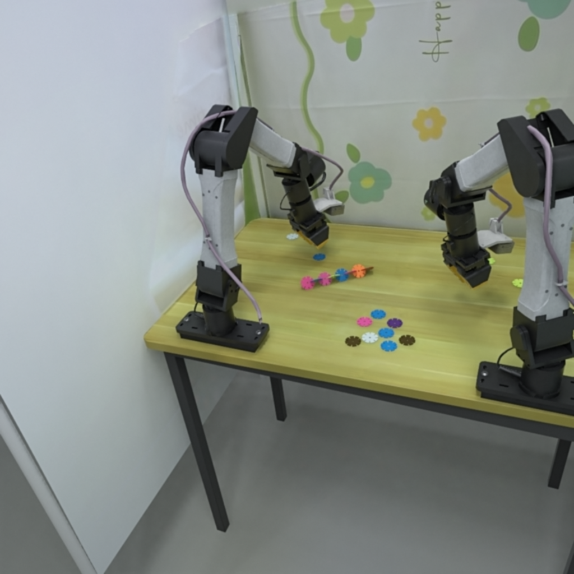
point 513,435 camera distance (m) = 1.8
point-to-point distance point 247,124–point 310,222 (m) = 0.4
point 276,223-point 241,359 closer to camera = point 241,359
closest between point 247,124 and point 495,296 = point 247,124
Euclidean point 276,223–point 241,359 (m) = 0.6
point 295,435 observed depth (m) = 1.9
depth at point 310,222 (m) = 1.3
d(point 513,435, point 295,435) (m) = 0.7
